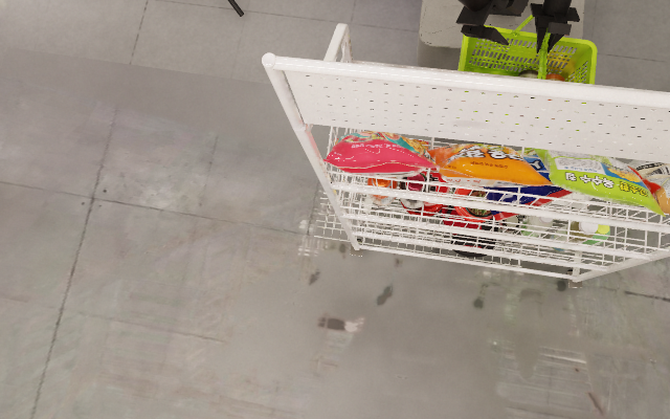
Q1. What's the distance to the orange snack bag at (476,161) from the camera position?
(A) 0.9 metres
(B) 1.6 metres
(C) 2.9 metres
A1. (A) 0.9 metres

Q2. The snack rack at (360,89) is how far from the camera?
(A) 0.6 metres
(B) 0.4 metres
A2. (A) 0.6 metres

Q3. What's the range from the camera to the green snack bag at (598,177)?
(A) 0.2 metres
(B) 0.1 metres
(C) 0.5 metres
(D) 0.9 metres
A3. (D) 0.9 metres

Q4. Give an estimate of the distance between the point at (454,290) and the orange snack bag at (476,161).
(A) 2.2 metres
(B) 1.1 metres
A4. (B) 1.1 metres

Q5. How far is the point at (300,189) from where the picture was taken?
(A) 2.1 metres
(B) 1.3 metres
(C) 0.9 metres
A5. (A) 2.1 metres

